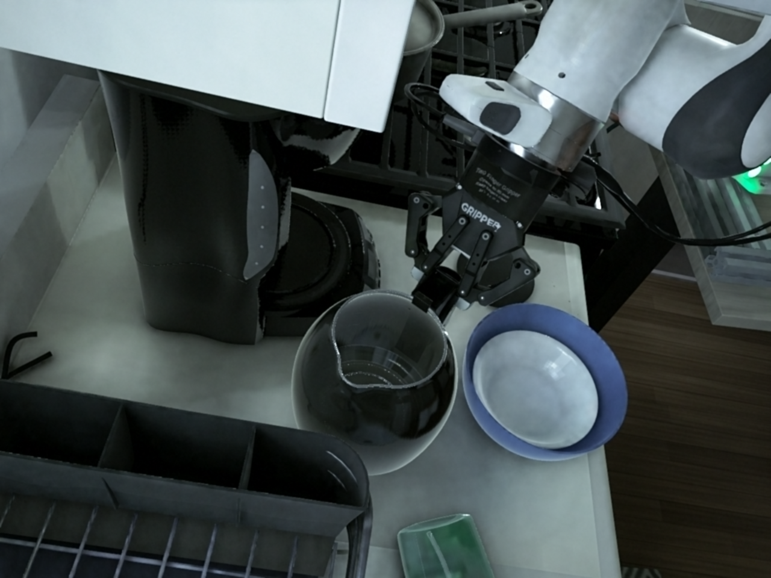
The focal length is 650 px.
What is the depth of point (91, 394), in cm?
45.8
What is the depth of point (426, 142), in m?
0.87
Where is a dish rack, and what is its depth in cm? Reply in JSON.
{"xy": [120, 557], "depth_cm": 48.8}
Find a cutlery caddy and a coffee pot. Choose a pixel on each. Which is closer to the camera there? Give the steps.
Cutlery caddy: at (108, 464), depth ≈ 45.1 cm
Coffee pot: at (402, 392), depth ≈ 51.9 cm
Comparison: 45.1 < 51.9
Answer: cutlery caddy
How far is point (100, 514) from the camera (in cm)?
52.3
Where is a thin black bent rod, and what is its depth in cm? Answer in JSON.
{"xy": [29, 335], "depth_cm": 60.5}
